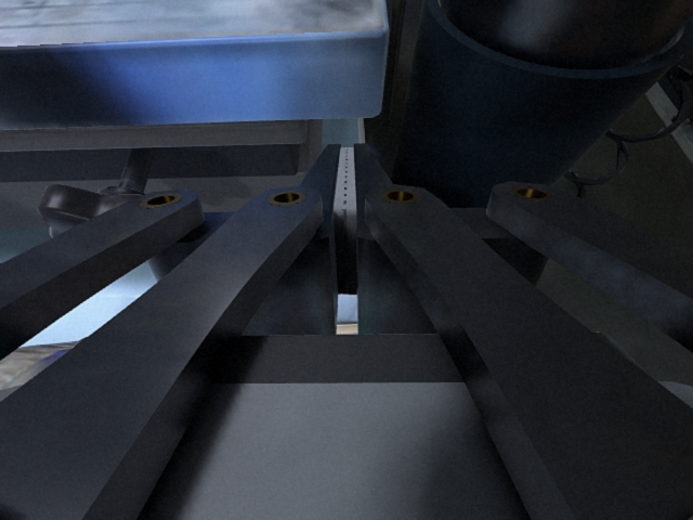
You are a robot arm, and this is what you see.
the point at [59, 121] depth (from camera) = 100 millimeters.
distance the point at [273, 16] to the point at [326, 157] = 42 millimeters.
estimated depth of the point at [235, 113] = 98 millimeters.
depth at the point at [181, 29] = 79 millimeters.
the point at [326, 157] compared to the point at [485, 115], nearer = The point at [326, 157].
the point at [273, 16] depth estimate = 80 millimeters.
